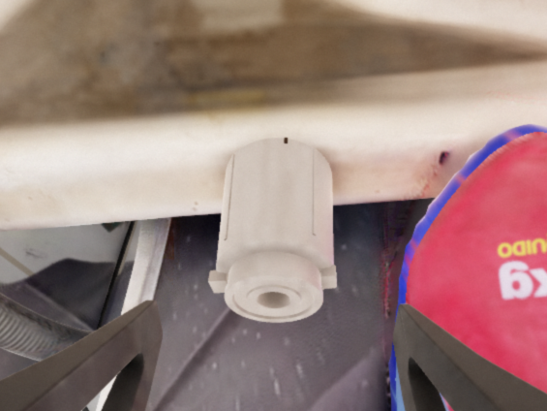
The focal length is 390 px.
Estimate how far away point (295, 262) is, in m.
0.13
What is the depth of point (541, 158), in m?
0.13
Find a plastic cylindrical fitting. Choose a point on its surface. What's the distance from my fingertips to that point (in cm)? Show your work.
Where the fingertips would meet: at (277, 319), depth ≈ 11.5 cm
Plastic cylindrical fitting: at (286, 224), depth ≈ 13.3 cm
Ahead = object depth − fingertip depth = 13.3 − 11.5 = 1.8 cm
Right of the fingertips ≈ 0.3 cm
Down from the fingertips ≈ -2.8 cm
Straight-line distance = √(ahead² + right² + down²) = √(1.8² + 0.3² + (-2.8)²) = 3.3 cm
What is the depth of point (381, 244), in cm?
21.2
